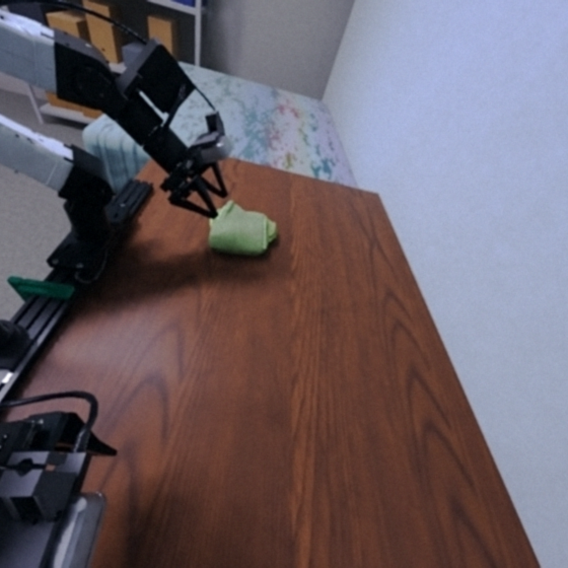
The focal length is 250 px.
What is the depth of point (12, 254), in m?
1.317
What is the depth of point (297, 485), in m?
0.345
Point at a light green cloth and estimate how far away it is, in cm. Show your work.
Pixel: (232, 221)
Edge pixels: (211, 225), (276, 231)
Apparent span = √((276 − 211)² + (231 − 225)²) = 65 px
Real span ≈ 16.4 cm
Distance = focal length × real span ÷ apparent span = 250 × 16.4 ÷ 65 = 63.1 cm
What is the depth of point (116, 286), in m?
0.481
